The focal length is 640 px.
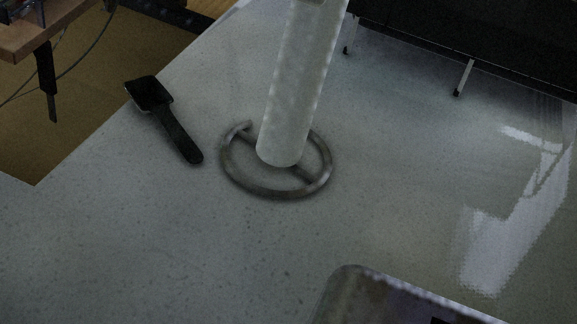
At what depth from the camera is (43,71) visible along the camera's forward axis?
128.7 cm

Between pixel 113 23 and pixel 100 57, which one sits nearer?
pixel 100 57

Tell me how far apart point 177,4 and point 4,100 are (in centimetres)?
69.6

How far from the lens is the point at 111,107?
85.25 inches

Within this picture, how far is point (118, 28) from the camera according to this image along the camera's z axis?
2.499 metres

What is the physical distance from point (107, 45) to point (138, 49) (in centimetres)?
11.5

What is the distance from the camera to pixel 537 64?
0.877 m

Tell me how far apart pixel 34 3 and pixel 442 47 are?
75.0 centimetres

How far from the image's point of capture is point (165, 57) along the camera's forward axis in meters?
2.422

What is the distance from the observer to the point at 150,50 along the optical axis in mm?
2436

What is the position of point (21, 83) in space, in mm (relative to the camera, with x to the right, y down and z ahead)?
(-911, -268, 2172)

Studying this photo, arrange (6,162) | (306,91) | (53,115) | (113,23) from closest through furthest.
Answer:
(306,91), (53,115), (6,162), (113,23)

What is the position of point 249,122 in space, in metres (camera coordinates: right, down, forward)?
(-0.049, -0.050, 0.812)

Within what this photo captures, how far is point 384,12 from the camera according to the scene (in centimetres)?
91.3

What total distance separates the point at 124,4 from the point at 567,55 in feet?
6.292

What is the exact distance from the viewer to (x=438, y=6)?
876 millimetres

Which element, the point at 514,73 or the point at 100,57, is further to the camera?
the point at 100,57
